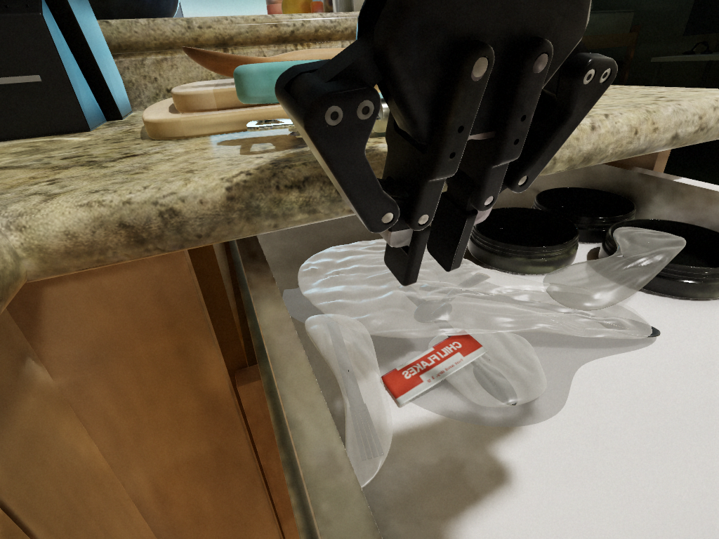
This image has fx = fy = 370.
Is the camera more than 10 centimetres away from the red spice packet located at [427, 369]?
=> Yes.
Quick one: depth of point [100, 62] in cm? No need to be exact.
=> 41 centimetres.
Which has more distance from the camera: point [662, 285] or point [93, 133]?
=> Point [93, 133].
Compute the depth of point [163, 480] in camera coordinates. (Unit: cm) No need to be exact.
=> 30 centimetres.
